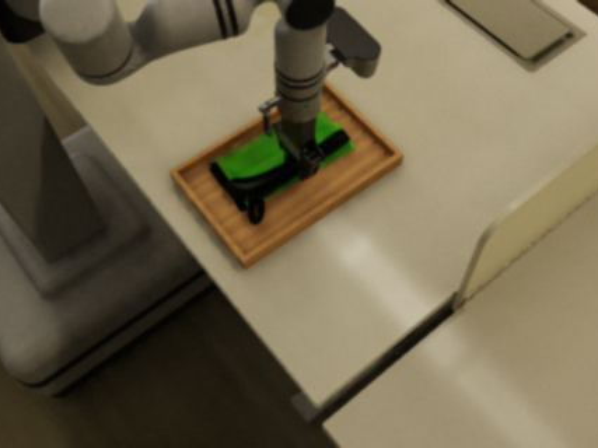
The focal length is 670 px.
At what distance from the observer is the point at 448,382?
85.8 centimetres

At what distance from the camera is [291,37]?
0.691 meters

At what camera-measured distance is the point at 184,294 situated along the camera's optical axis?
65.82 inches

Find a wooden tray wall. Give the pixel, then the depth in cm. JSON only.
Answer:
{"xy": [275, 240], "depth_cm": 92.4}

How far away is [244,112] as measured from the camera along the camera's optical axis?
1.066 meters

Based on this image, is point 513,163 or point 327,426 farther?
point 513,163

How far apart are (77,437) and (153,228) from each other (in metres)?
0.553

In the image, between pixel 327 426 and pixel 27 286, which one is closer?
pixel 327 426

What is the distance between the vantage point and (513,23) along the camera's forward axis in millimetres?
1144

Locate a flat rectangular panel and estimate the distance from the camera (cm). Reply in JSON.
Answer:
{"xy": [560, 44], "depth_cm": 116.4}

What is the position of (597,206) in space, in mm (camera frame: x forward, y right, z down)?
(981, 439, -26)

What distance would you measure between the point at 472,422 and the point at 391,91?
0.528 meters

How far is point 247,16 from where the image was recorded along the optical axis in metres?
0.653

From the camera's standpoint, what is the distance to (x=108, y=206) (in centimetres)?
156.4

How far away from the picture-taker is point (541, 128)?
103.9 cm

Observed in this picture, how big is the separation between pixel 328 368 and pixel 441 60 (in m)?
0.559

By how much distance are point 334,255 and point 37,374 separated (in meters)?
0.872

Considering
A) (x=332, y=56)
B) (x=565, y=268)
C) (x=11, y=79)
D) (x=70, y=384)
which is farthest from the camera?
(x=70, y=384)

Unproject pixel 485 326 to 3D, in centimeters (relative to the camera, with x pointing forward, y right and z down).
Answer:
(89.4, 24.9, 13.8)
